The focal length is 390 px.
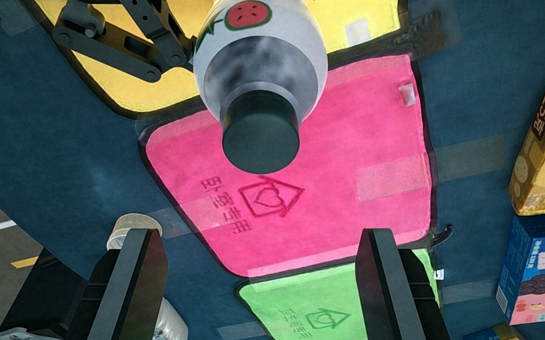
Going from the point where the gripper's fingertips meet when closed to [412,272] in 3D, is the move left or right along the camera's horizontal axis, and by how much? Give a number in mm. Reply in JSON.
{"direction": "right", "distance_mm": 39}

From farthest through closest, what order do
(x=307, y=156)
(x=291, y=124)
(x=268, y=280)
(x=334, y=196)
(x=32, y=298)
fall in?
(x=32, y=298)
(x=268, y=280)
(x=334, y=196)
(x=307, y=156)
(x=291, y=124)

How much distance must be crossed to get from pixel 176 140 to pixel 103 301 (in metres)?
0.33

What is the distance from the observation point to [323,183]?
44.6 cm

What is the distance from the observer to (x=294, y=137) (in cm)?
14.2

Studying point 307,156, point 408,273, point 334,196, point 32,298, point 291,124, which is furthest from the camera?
point 32,298

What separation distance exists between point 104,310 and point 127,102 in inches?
12.62

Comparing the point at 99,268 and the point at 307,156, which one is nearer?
the point at 99,268

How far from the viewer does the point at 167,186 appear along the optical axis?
0.45 meters

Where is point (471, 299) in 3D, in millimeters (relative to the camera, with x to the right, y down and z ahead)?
(316, 205, 614)

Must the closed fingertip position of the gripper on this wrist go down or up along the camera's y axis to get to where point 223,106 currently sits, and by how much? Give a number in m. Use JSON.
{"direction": "up", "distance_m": 0.049}

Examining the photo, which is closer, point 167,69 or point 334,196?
point 167,69

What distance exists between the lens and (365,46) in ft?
1.10

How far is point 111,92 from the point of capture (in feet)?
1.20

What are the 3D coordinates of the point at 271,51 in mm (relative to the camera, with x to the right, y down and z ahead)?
(0, -48, 157)

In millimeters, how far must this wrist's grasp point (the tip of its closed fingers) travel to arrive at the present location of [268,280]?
479

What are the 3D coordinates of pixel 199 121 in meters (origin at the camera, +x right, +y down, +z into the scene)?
(-0.073, -0.049, 0.390)

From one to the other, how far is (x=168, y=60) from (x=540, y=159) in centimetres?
35.5

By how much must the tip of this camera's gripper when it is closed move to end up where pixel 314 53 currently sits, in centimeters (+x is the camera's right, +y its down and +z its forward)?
(2.2, -7.5, 5.9)

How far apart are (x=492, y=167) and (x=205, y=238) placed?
1.164ft

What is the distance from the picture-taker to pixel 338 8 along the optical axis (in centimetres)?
31.6

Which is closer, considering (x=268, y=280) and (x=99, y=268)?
(x=99, y=268)

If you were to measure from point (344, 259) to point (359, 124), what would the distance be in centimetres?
22.2

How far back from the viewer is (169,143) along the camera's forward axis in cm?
40.7

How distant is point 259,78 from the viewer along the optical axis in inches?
6.08

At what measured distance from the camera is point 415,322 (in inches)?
3.30

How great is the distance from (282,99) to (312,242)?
0.39 m
